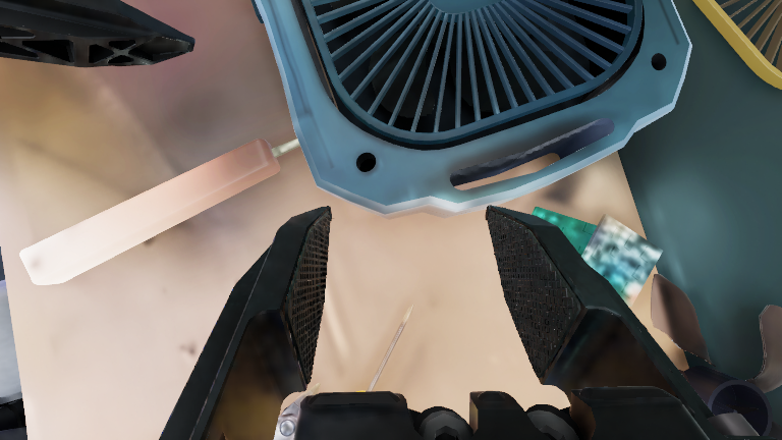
Q: Horizontally speaking, is the fan grille at column 757, row 66 right of the tool tip?
A: yes
Q: Work out how far the gripper fingertips are from point column 109, row 32. (in cm)
A: Around 12.7 cm, I'd say.
Q: How far does the arm still need to advance before the fingertips are even with the fan grille at column 757, row 66 in cm?
A: The fan grille at column 757, row 66: 12.3 cm.
Q: Distance of point column 107, row 234 from the gripper fingertips in cm?
A: Around 16.5 cm to point column 107, row 234.
